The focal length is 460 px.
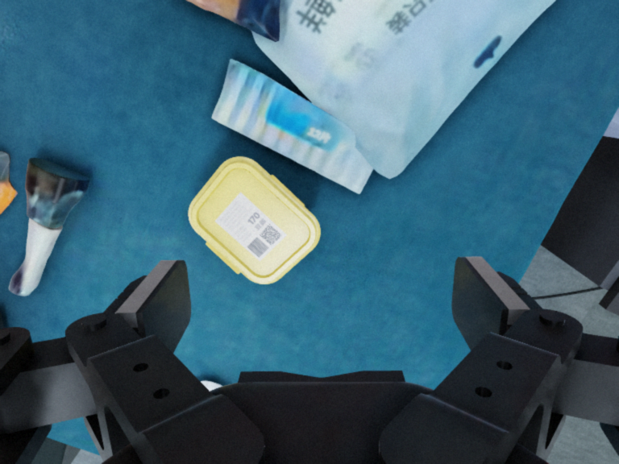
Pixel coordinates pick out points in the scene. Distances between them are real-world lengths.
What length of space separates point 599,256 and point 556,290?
891 mm

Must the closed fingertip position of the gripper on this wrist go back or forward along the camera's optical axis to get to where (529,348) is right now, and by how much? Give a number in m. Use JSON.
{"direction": "back", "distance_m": 0.071}

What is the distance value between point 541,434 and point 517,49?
1.189 ft

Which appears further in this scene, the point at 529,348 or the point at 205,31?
the point at 205,31

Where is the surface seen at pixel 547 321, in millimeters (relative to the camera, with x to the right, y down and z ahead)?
(51, 19, 97)

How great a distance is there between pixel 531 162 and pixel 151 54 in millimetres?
335

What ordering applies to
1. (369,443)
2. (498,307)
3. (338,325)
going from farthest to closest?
(338,325) → (498,307) → (369,443)

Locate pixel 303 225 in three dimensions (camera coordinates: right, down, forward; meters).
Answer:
(-0.005, -0.005, 0.359)

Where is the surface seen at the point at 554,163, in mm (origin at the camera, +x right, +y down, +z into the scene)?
(212, -59, 393)

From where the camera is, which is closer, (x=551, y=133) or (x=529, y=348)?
(x=529, y=348)

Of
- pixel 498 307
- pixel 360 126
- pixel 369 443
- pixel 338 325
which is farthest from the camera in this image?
pixel 338 325

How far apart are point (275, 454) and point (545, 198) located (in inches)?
15.86

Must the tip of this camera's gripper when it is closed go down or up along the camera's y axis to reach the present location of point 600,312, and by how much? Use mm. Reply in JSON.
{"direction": "down", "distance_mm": 207}

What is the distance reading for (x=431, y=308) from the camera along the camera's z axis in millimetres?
437

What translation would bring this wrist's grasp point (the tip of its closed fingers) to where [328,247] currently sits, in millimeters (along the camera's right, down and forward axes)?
(14, -1, 270)

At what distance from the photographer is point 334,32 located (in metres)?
0.355

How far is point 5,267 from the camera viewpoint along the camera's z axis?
0.439 m

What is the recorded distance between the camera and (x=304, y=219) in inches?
13.96

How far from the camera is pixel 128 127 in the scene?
396 millimetres

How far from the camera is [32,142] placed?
40.2cm

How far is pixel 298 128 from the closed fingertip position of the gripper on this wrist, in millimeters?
247

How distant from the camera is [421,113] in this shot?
366 millimetres

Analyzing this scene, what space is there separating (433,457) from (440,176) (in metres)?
0.367

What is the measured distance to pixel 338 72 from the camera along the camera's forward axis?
1.191ft

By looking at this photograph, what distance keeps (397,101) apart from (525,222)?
0.536ft

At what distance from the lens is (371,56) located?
356 mm

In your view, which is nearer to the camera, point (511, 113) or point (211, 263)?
point (511, 113)
